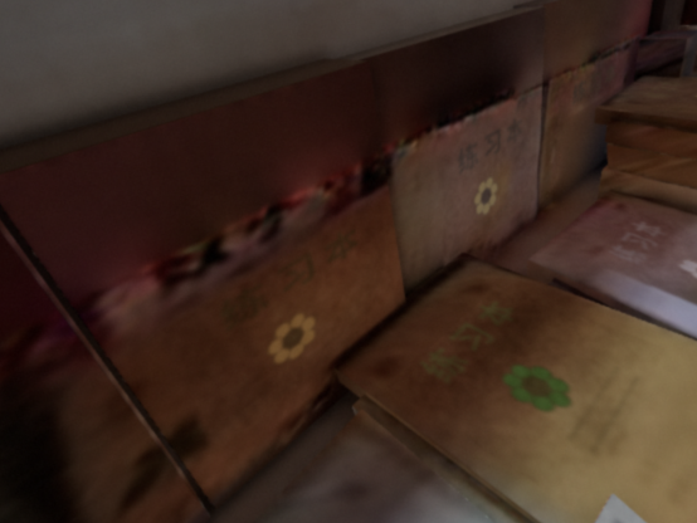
Depth of the spot at (125, 38) from the viewer? Report lengths in cm. No need to be exact.
17 centimeters.
How much distance lies between the spot at (125, 38) and the spot at (495, 318), point to point? Report lengths in cm. No need to be exact.
23 centimeters.
Which of the spot at (120, 121) and the spot at (495, 318) is at the front, depth-wise?
The spot at (120, 121).
Depth ordering question: the spot at (482, 454) in front of the spot at (403, 189) relative to the camera?
Yes.
Not the pixel distance, the real one: how far is the spot at (482, 454) from the spot at (481, 301)? Report lengths in cm. No need to be exact.
10 centimeters.
